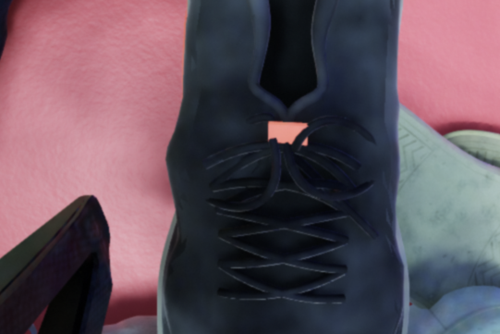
lateral delta fingertips to the spot at (213, 124)
(in m) Answer in a sentence.
=> The lateral move that lines the hand up with the spot at (213, 124) is 0.031 m left.
Guess how far the spot at (335, 279) is from the lens. (in m) Answer in a sentence.
=> From the viewpoint of this photo, the spot at (335, 279) is 0.171 m away.
sideways move needed to align with the spot at (363, 80) (m)? Answer in a sentence.
=> To be in line with the spot at (363, 80), the fingertips should slide 0.020 m right.
how much do we shift the wrist sideways to center the fingers on the spot at (335, 279)
(in m) Answer in a sentence.
=> The left/right gap between the gripper fingers and the spot at (335, 279) measures 0.012 m right.
The spot at (213, 124) — how far ahead of the fingertips along the approach axis (m)? Answer in a sentence.
=> The along-axis distance from the fingertips to the spot at (213, 124) works out to 0.056 m.
